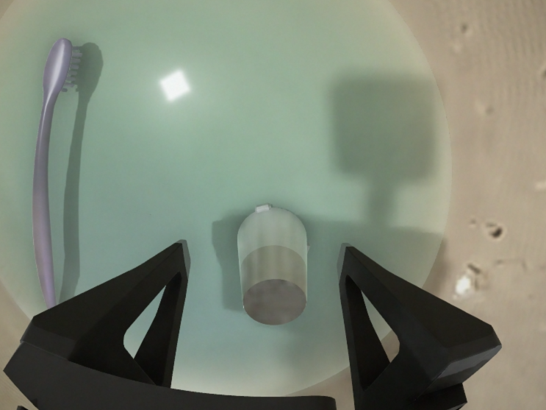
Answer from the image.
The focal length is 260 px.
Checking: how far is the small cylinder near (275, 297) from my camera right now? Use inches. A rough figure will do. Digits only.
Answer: 4
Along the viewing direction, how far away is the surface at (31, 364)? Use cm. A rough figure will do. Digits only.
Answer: 3
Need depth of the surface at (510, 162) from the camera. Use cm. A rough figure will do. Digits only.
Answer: 7
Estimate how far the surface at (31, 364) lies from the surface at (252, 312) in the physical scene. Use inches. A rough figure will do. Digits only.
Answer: 3
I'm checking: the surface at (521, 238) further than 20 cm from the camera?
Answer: nope
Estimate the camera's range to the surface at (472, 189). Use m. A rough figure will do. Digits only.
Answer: 0.09
